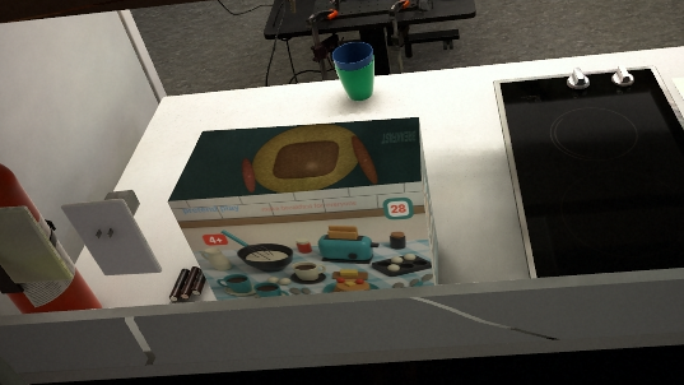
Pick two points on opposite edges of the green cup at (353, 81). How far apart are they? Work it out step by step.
True size ≈ 6.2 cm
Opposite edges: (342, 85), (374, 76)
Size in pixels = √((374 − 342)² + (85 − 76)²) = 33 px
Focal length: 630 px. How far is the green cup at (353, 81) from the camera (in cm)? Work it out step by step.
Depth = focal length × true size / size in pixels = 630 × 6.2 / 33 = 118.4 cm
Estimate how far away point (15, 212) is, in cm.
64.7
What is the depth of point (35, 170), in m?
1.007
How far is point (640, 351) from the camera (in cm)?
94.0
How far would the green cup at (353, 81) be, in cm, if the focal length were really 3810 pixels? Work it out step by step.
Depth = focal length × true size / size in pixels = 3810 × 6.2 / 33 = 715.8 cm
